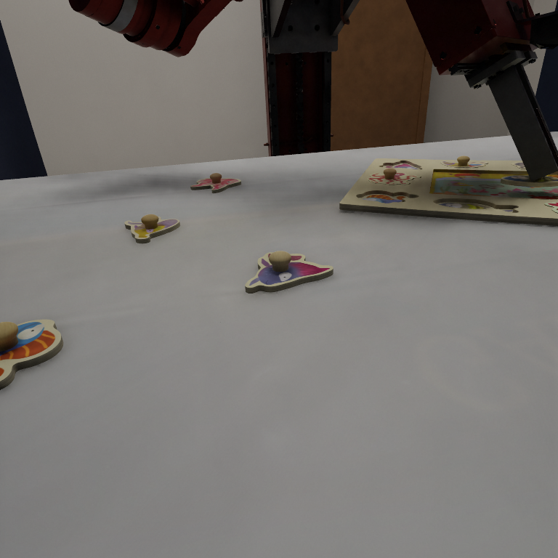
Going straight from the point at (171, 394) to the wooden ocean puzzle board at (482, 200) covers 30.6 centimeters.
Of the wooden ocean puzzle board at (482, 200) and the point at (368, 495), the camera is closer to the point at (368, 495).
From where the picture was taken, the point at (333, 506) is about 10.9 centimeters away.
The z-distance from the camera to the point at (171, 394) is 15.2 centimeters.
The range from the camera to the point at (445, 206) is 32.5 centimeters.
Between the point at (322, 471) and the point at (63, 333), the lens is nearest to the point at (322, 471).
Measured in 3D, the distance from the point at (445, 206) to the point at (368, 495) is 27.0 centimeters.
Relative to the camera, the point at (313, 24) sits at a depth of 75.7 centimeters.
